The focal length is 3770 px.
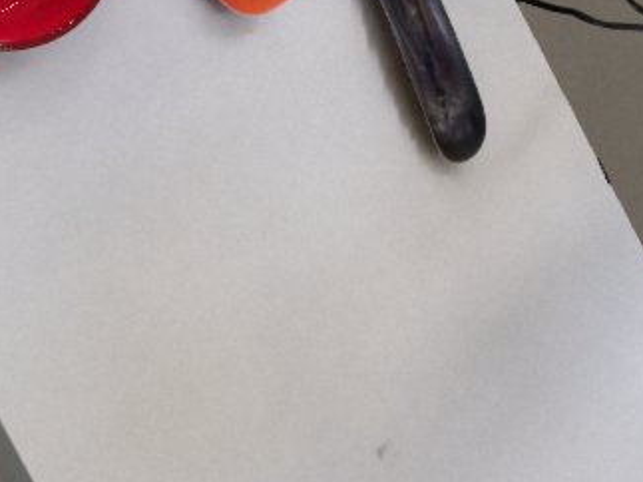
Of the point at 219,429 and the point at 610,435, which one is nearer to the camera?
the point at 219,429

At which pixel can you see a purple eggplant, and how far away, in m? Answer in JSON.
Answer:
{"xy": [458, 98], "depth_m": 2.530}

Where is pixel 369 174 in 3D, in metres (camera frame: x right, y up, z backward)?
(0.032, 0.044, -2.505)

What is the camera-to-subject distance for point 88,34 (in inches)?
93.10

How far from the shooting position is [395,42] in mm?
2557

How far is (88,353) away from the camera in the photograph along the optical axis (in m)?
2.29

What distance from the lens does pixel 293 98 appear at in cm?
247.5

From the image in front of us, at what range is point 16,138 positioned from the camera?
7.548 ft

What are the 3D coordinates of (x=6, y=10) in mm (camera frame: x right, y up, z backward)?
(-193, 141, -2317)

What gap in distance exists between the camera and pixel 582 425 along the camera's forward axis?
101.68 inches

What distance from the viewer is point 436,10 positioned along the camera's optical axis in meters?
2.53

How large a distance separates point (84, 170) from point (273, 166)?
0.532ft

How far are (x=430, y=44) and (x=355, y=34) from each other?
5.2 cm

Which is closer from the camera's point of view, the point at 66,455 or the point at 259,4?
the point at 66,455

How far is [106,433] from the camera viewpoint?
2.29 metres

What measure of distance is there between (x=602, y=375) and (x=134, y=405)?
43.3 cm

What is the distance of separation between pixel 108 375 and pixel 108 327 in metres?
0.03

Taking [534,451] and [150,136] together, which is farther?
[534,451]
